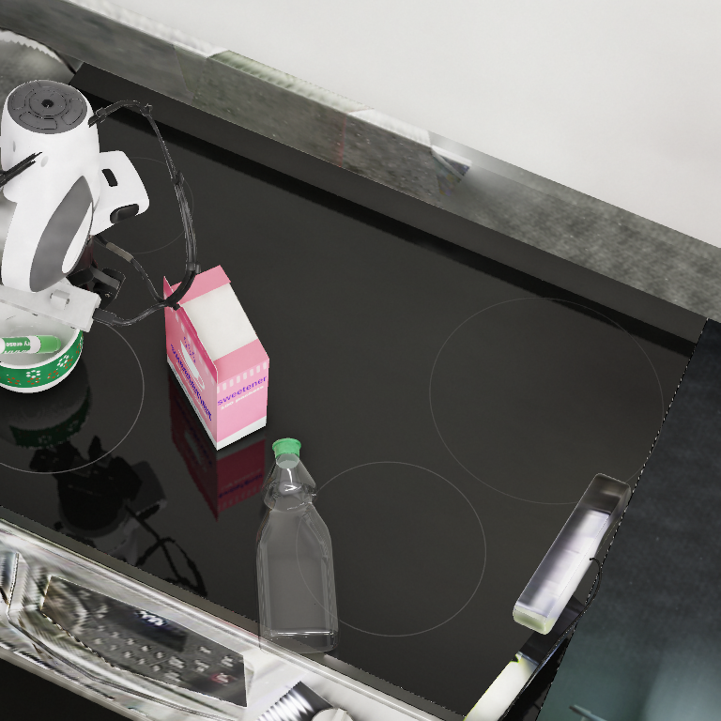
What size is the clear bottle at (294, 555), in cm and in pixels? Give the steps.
True span: about 21.3 cm
Opposite edges: (289, 453), (300, 654)
Span in the image = sqrt((300 - 289)^2 + (654 - 453)^2) = 201 px
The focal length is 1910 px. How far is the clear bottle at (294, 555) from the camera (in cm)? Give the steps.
Depth = focal length * true span / span in the image = 1910 * 21.3 / 201 = 202.4 cm
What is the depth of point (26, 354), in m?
2.09
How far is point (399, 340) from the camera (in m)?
2.14
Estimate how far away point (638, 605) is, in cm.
200.1
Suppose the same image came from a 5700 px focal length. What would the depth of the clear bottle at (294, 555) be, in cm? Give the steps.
Depth = focal length * true span / span in the image = 5700 * 21.3 / 201 = 604.0 cm
